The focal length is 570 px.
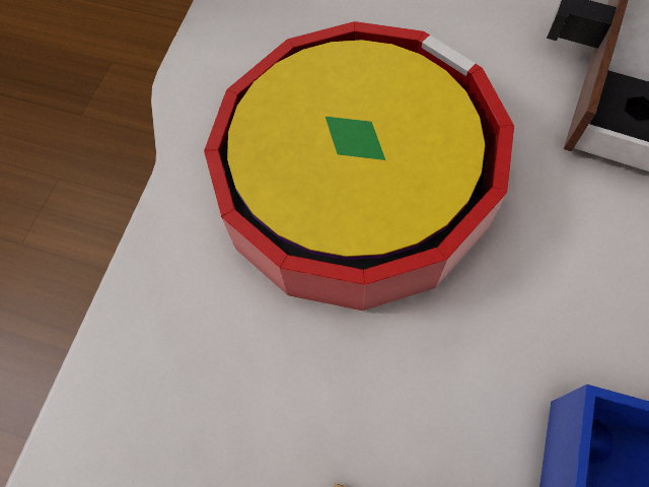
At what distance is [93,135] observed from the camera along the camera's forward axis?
1.240 meters

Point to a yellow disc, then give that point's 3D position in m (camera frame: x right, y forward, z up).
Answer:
[365,135], at (0.020, 0.281, 0.053)

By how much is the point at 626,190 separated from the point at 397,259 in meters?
0.144

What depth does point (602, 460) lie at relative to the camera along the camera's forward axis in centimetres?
23.4

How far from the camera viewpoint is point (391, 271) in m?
0.251

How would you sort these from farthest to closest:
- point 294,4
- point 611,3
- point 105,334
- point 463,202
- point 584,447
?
point 294,4 > point 611,3 > point 105,334 > point 463,202 > point 584,447

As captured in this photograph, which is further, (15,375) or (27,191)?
(27,191)

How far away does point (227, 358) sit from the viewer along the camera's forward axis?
0.278m

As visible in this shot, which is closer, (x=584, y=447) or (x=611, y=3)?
(x=584, y=447)

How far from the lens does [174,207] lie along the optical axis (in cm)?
31.3

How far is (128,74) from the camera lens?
130.6cm

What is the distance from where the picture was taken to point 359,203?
26.5 cm

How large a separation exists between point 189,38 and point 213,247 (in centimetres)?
15.0

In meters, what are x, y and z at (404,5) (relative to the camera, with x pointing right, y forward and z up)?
(0.052, 0.369, 0.155)

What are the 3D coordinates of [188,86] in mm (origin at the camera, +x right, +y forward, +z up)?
(-84, 348, 96)

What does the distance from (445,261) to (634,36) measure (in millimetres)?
204

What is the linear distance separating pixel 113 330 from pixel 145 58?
1184 millimetres

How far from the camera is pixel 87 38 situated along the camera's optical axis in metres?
1.357
